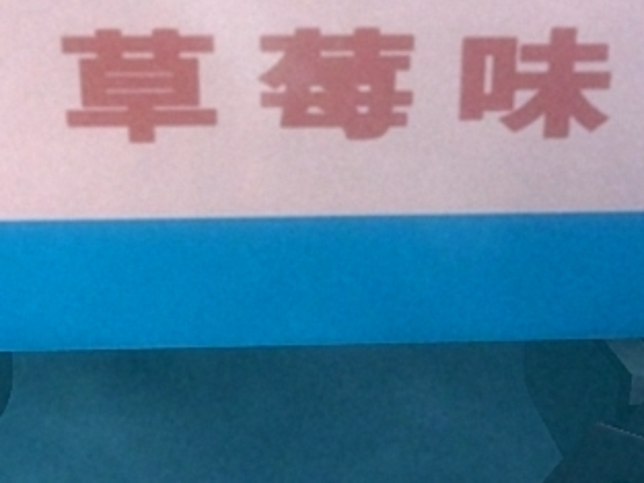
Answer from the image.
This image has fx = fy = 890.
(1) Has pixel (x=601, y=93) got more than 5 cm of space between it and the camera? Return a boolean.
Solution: True
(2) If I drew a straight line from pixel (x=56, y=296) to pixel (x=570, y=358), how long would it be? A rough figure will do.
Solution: 7 cm.
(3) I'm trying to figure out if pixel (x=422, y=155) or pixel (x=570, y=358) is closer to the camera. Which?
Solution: Pixel (x=422, y=155).
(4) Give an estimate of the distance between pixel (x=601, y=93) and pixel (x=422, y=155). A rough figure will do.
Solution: 2 cm.
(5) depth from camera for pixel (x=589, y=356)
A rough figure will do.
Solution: 12 cm.
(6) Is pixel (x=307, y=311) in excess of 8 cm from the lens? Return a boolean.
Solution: True
